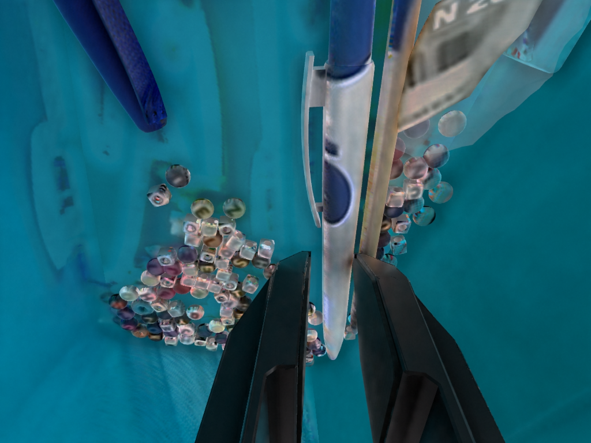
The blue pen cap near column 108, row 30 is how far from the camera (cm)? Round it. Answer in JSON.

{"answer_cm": 6}

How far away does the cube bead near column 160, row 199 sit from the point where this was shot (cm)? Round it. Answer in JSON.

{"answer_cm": 9}

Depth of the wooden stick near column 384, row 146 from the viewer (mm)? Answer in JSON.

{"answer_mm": 79}

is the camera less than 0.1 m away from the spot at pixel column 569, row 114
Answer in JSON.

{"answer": true}

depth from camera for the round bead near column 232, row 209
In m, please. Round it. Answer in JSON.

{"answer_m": 0.10}

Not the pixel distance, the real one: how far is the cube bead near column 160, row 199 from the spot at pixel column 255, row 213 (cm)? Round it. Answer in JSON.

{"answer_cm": 3}

